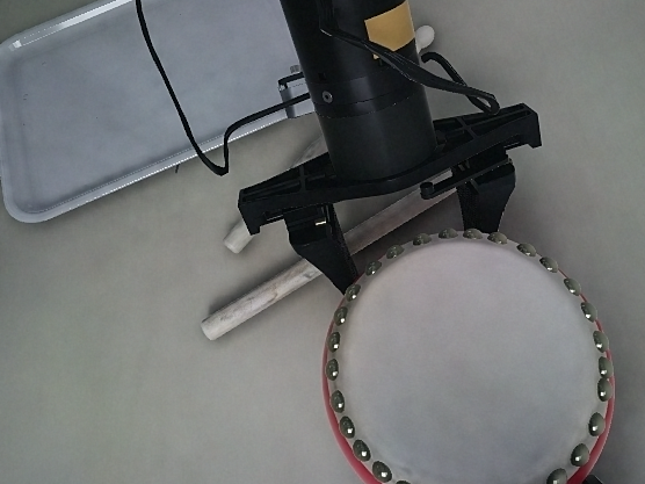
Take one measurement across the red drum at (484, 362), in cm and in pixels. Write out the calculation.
Physical size: about 12.2 cm
Endpoints: (322, 362), (612, 362)
Apparent size = 612 - 322 = 290 px
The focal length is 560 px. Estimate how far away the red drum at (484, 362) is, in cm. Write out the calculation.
Depth = focal length * physical size / apparent size = 560 * 12.2 / 290 = 23.6 cm
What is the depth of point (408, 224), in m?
0.382
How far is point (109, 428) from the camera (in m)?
0.352
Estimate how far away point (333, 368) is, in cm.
24.5
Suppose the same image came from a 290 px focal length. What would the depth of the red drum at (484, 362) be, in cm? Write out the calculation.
Depth = focal length * physical size / apparent size = 290 * 12.2 / 290 = 12.2 cm
